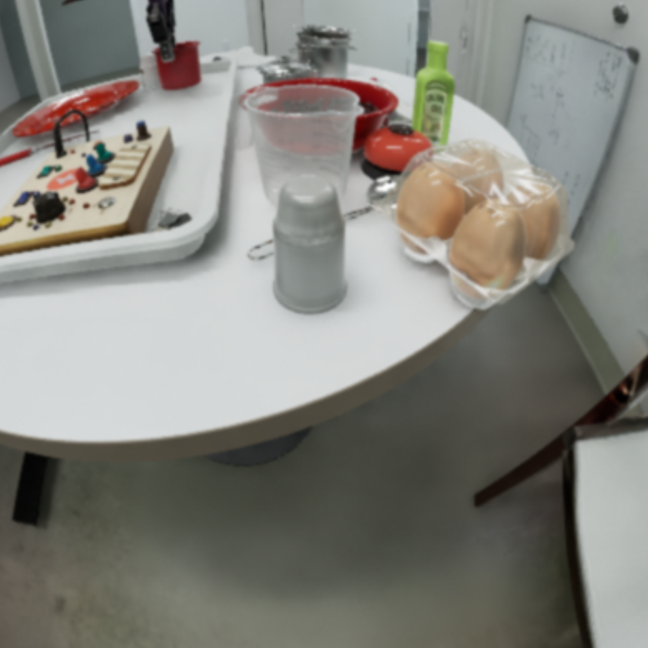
would the grey shaker located at (x=297, y=284) be more than 4.9 centimeters across
Reply YES or NO.
NO.
How long do you think the grey shaker located at (x=297, y=284) is? Tell me briefly.
close to 7.7 centimeters
Can you measure the clear measuring cup located at (x=325, y=142) to the green bottle located at (x=428, y=112)? Tell me briefly.
About 17.6 centimeters, straight-line.
What is the distance between the red mug located at (x=189, y=74) and the grey shaker located at (x=297, y=284), measured point to point? Tell me briefly.
Straight line: 57.5 centimeters.
